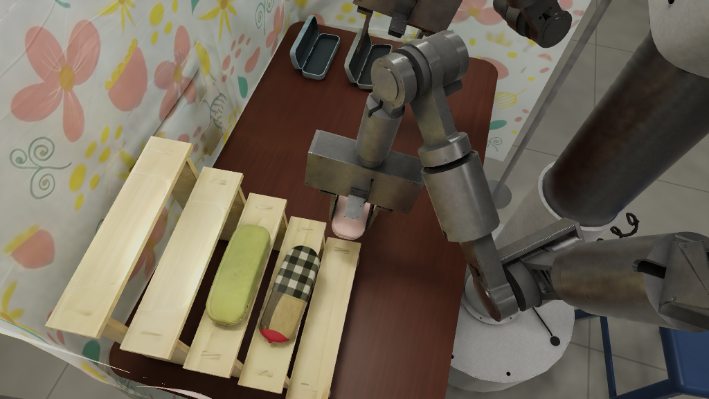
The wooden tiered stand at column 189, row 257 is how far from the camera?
24.9 inches.
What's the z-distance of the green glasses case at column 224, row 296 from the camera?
24.7 inches.
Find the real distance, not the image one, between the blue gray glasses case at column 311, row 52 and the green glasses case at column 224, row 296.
30.1 inches.
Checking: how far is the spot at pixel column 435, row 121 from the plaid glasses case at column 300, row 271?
13.9 inches.
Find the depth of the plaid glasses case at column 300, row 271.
28.1 inches.
